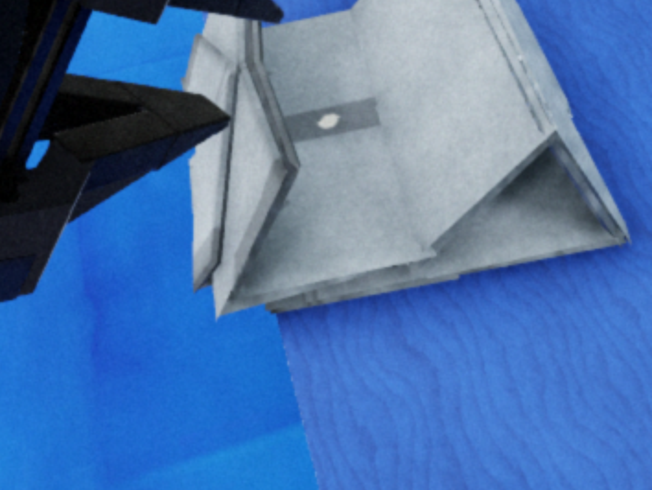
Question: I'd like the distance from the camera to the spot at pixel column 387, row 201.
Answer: 37.7cm

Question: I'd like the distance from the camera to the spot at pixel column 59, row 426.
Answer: 44.4cm

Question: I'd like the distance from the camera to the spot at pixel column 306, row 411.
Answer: 34.4cm

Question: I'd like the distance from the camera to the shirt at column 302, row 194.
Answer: 38.8cm

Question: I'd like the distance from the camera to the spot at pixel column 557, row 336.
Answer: 34.9cm

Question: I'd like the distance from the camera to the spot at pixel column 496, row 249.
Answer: 37.0cm

